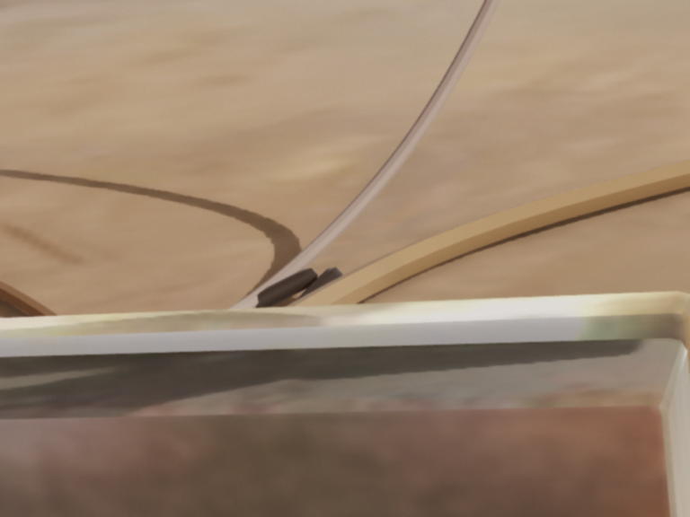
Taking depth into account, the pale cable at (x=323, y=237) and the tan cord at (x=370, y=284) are 1.4in apart.
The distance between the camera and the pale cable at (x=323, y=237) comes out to 29.8in.
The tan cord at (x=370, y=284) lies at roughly 28.6in from the camera.
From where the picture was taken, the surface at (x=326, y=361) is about 21.5in away.
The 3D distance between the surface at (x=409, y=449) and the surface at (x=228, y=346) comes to 2.5in.
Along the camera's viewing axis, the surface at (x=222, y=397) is 20.9in out.
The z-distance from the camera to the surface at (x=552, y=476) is 20.1in.
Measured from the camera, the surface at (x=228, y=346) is 22.2in away.
